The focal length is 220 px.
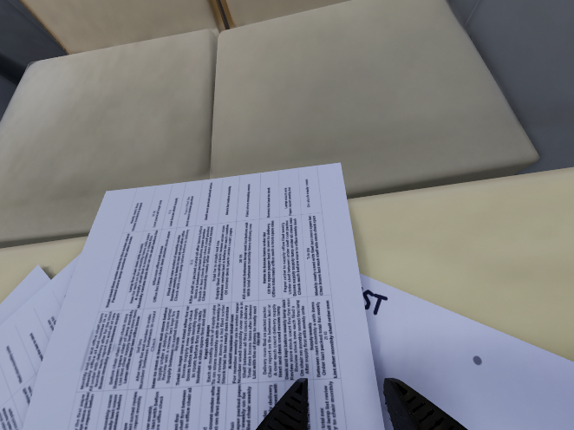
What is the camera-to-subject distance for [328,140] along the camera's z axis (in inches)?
21.22

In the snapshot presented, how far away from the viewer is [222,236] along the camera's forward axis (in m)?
0.17

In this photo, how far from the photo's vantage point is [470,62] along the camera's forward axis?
530 millimetres

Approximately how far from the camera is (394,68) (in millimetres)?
568

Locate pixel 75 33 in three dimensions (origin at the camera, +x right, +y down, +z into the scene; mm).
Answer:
(-853, -745, 928)

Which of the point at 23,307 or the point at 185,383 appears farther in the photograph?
the point at 23,307

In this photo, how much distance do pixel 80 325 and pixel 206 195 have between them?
0.390ft

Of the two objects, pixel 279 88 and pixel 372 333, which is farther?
pixel 279 88

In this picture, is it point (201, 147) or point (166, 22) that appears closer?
point (201, 147)

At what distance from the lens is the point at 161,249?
171mm

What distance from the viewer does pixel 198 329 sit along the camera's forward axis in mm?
145

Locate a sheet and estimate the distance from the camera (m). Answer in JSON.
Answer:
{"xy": [22, 292], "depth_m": 0.184}

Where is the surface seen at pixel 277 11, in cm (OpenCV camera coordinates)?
(-3.0, -79.9, 83.1)

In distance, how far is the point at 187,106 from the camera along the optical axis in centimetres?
67.1

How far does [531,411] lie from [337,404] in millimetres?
101

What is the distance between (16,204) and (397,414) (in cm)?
99.8

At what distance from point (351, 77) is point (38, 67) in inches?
45.38

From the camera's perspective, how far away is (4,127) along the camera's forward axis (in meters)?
0.79
